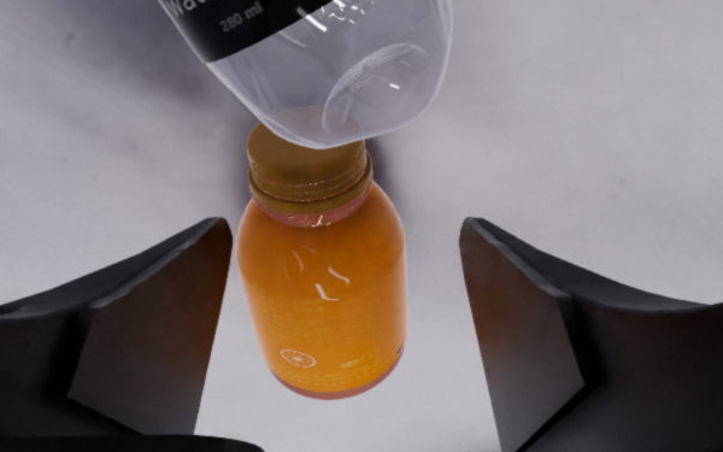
What is the distance between the camera and the orange plastic bottle at x=335, y=332 in millimeters? 173
Please tell me the depth of the spot at pixel x=713, y=369 as seen from the camera. Use millimeters. 51
What's nearer the camera in this picture, the spot at pixel x=401, y=260 or the spot at pixel x=264, y=164? spot at pixel x=264, y=164
the depth at the spot at pixel x=444, y=270 in millimeters? 253
How far off is the spot at pixel x=24, y=122 from whoever took this picture in millimeters? 182
The spot at pixel x=378, y=191 — depth in millimeters? 177
Find the depth of the spot at pixel x=299, y=371. Use millimeters. 191
